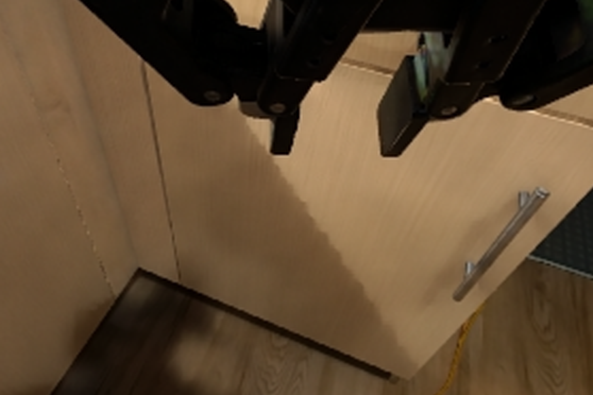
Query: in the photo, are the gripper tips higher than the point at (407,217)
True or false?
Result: True.
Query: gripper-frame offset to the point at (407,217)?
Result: Right: 15.1 centimeters, up: 4.7 centimeters, forward: 33.3 centimeters.
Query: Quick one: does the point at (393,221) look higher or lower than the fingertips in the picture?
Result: Lower.
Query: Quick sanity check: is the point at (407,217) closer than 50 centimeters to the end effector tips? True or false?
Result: True.
